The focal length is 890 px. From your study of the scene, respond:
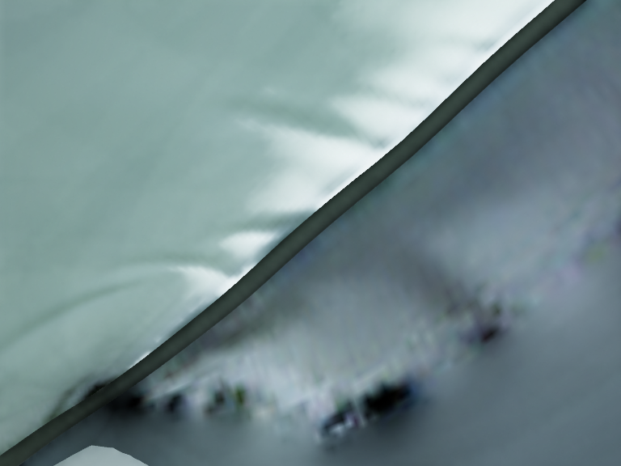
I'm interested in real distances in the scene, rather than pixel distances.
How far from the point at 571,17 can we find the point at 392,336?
0.313ft

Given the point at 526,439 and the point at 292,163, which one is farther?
the point at 292,163

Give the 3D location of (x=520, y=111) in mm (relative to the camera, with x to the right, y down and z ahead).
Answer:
(55, -32, 234)

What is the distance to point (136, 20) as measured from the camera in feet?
0.566

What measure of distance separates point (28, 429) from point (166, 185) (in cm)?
8.5

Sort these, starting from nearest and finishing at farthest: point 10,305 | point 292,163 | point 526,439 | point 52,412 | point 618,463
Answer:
point 618,463
point 526,439
point 10,305
point 292,163
point 52,412

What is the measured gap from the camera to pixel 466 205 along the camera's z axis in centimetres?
23.9

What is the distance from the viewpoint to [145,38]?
18.0 cm

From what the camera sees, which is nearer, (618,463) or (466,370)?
(618,463)

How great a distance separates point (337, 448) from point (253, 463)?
1.02 inches

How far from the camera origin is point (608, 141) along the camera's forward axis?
224mm

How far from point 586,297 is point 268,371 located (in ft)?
0.313

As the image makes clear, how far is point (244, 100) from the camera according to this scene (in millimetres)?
222

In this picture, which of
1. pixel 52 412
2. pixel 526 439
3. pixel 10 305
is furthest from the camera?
pixel 52 412

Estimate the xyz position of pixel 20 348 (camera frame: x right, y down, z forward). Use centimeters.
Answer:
(-7.7, 3.1, 23.9)

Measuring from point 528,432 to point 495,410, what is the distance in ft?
0.045

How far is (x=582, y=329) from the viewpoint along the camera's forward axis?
210mm

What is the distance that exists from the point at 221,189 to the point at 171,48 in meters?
0.060

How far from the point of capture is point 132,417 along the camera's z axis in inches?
11.13

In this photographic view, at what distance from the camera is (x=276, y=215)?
0.253m

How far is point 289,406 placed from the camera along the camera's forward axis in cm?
25.4

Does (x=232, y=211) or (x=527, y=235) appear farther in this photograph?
(x=232, y=211)

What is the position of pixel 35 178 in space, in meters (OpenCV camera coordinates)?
(-0.059, -0.012, 0.190)
